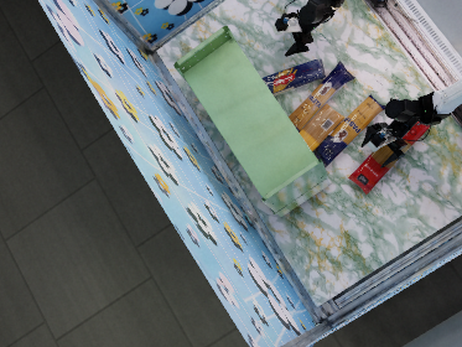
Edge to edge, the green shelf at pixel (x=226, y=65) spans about 0.6 feet.
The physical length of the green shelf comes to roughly 1.9 feet.
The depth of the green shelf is 5.8 feet.
